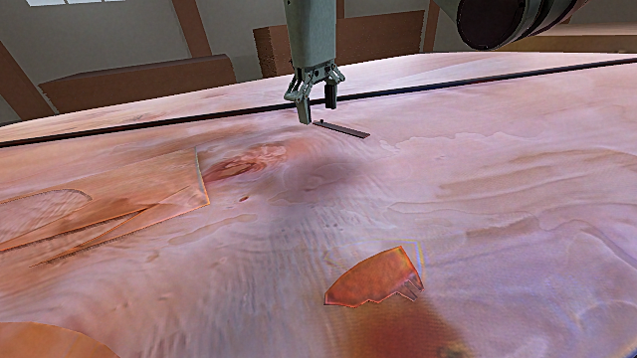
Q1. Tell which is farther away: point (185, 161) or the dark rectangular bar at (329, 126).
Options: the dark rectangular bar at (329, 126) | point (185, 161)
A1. the dark rectangular bar at (329, 126)

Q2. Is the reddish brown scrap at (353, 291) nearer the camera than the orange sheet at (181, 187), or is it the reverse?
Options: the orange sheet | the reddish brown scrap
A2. the reddish brown scrap

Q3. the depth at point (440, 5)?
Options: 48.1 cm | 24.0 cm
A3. 24.0 cm

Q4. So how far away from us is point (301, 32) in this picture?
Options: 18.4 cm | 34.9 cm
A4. 34.9 cm

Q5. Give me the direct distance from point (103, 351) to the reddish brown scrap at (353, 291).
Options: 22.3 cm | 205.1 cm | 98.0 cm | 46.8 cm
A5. 22.3 cm

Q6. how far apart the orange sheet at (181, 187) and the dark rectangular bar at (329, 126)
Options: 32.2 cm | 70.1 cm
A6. 32.2 cm

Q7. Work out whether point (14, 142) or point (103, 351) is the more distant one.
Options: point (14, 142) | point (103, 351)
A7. point (14, 142)

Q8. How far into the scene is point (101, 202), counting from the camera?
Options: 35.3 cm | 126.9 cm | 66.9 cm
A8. 35.3 cm

